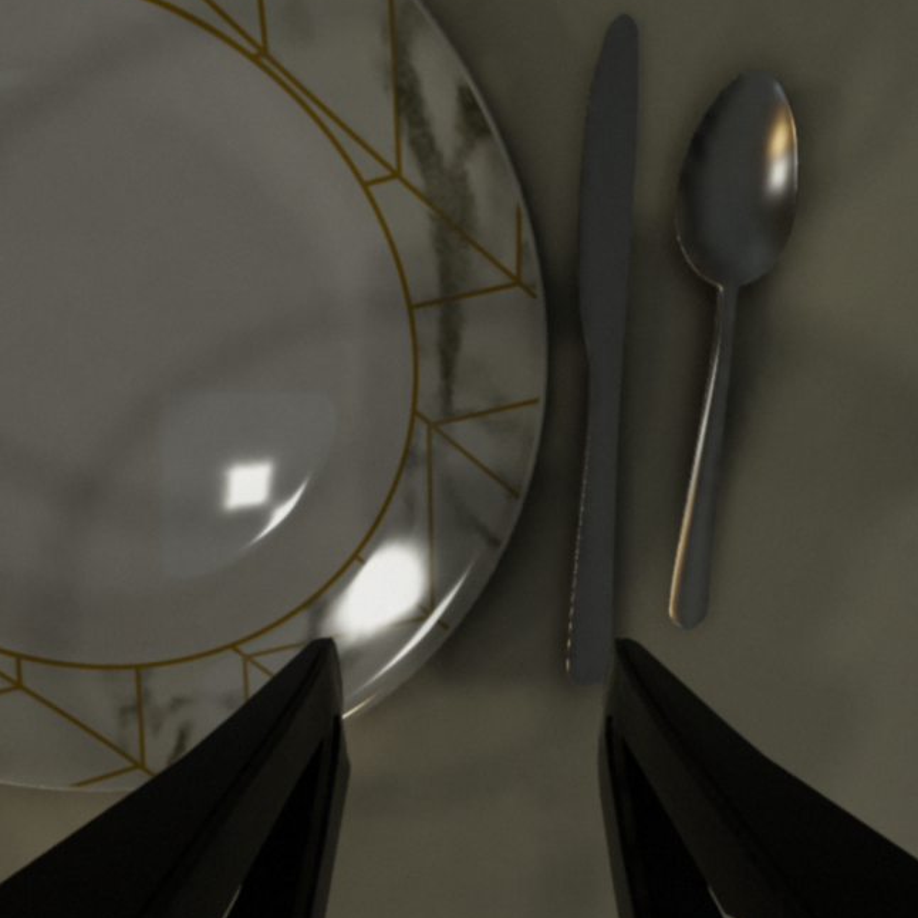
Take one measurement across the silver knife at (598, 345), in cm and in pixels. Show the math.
True size ≈ 20.4 cm
Edges: (581, 684), (615, 19)
Size in the image = √((615 − 581)² + (684 − 19)²) = 666 px
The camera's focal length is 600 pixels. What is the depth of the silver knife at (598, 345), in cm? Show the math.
Depth = focal length × true size ÷ size in the image = 600 × 20.4 ÷ 666 = 18.4 cm
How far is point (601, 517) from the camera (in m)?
0.20
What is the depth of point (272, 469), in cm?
18.4
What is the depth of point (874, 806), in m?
0.25
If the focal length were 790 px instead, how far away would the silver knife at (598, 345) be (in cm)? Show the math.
Depth = focal length × true size ÷ size in the image = 790 × 20.4 ÷ 666 = 24.2 cm
